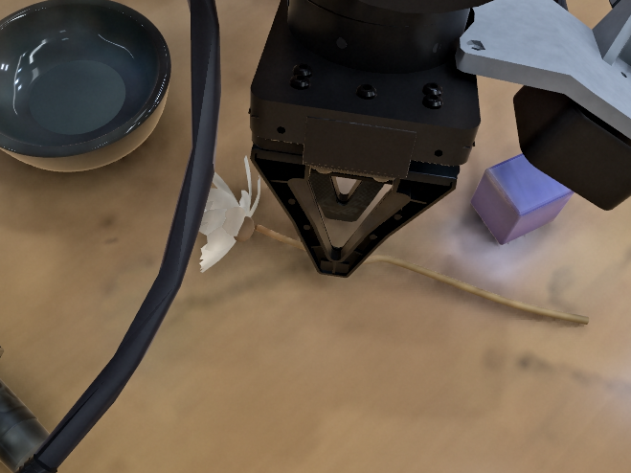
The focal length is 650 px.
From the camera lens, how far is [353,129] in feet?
0.60

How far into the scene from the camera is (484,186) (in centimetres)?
29.1

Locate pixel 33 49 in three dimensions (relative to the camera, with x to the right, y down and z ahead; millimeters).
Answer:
(-135, -89, 318)

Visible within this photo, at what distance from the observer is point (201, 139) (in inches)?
5.29

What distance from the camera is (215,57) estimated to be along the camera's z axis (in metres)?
0.13

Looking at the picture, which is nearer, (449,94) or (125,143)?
(449,94)

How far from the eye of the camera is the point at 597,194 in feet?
0.70

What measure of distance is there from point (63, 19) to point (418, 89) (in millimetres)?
207

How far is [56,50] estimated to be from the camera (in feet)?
1.06

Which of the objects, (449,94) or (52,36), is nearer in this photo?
(449,94)

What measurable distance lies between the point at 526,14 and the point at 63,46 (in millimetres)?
222

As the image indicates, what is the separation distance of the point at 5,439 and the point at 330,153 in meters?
0.16

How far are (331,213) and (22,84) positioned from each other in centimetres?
15.9

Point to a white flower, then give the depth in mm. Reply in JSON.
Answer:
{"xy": [229, 223], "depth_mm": 261}

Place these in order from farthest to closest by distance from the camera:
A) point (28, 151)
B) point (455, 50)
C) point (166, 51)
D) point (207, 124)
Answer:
point (166, 51) > point (28, 151) > point (455, 50) > point (207, 124)

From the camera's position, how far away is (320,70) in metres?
0.19

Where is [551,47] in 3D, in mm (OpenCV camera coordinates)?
(71, -57, 198)

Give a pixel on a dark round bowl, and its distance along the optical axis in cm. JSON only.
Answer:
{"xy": [38, 72], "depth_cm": 31.8}

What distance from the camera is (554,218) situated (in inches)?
11.99
